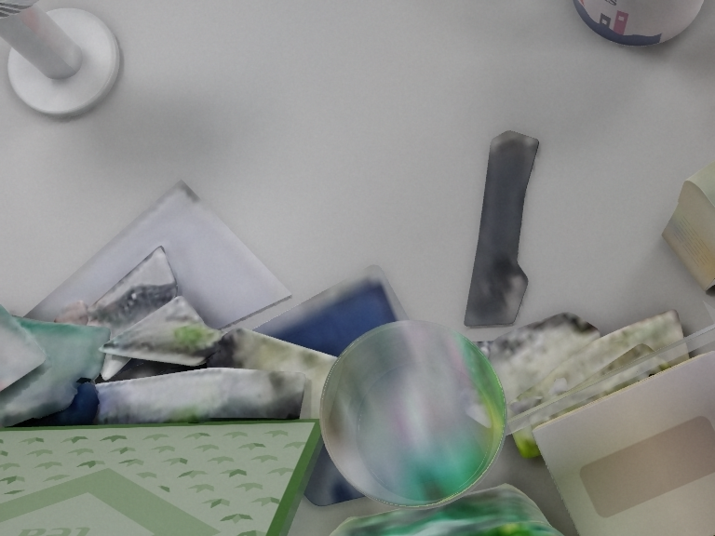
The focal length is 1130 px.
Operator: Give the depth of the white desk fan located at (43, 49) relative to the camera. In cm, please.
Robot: 67.3 centimetres.
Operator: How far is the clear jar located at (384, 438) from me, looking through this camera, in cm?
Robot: 54.1 centimetres.
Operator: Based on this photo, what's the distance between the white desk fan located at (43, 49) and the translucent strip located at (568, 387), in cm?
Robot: 36.2 centimetres.
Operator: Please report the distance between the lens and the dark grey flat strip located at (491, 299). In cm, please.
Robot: 66.0 centimetres.
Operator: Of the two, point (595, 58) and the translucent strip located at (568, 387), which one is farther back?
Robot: Point (595, 58).
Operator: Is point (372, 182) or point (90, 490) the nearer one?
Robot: Point (90, 490).
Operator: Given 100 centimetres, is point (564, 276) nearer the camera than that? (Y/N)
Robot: Y.
